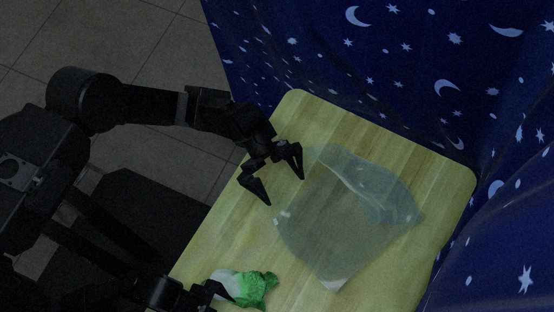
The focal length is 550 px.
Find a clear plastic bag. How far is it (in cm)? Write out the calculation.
Position in the image: (336, 213)
Endpoints: (286, 247), (382, 166)
Span in the image = sqrt((382 - 286)**2 + (247 - 166)**2) = 126 px
Actual span ~ 32.9 cm
Depth = focal length * actual span / span in the image = 550 * 32.9 / 126 = 143.6 cm
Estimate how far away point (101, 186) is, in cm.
210.2
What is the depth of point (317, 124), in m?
1.587
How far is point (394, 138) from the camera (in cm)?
155.1
